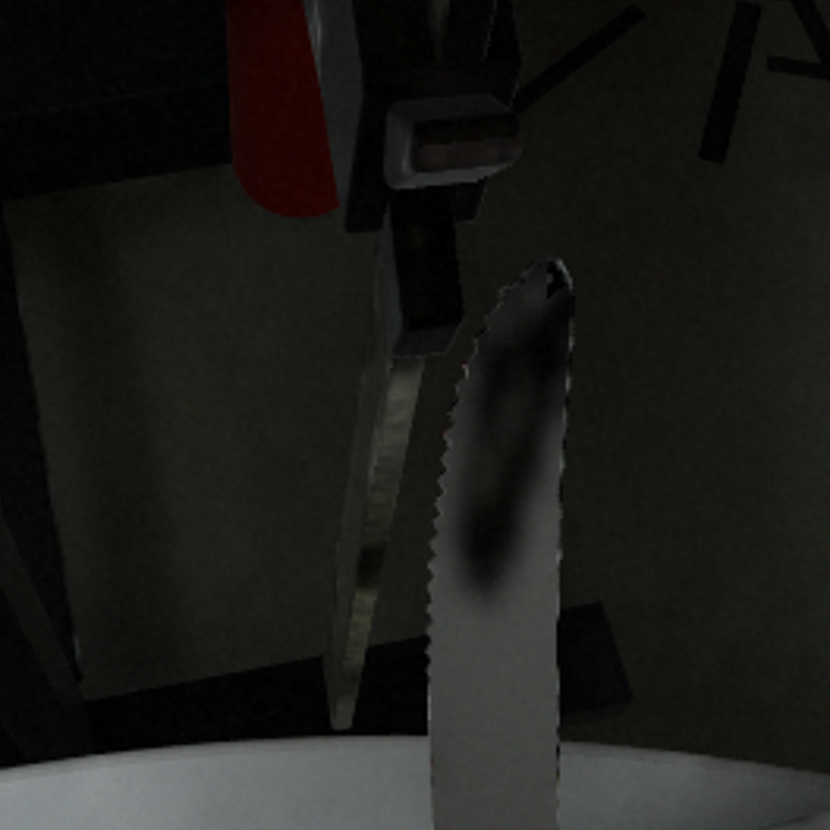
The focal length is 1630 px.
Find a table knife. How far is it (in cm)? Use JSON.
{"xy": [526, 403], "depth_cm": 18.4}
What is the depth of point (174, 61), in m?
0.974
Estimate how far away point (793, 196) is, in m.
1.203
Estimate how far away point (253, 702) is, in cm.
95.8
